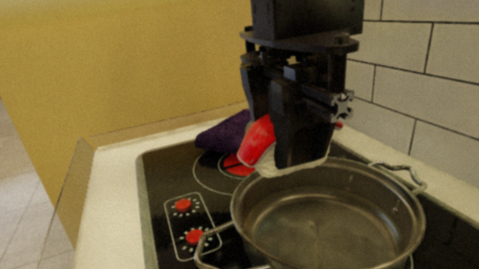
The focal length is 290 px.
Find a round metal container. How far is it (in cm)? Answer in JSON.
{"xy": [370, 216], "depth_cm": 18.5}
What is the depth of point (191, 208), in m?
0.221
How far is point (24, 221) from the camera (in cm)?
140.5
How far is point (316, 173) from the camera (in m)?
0.205
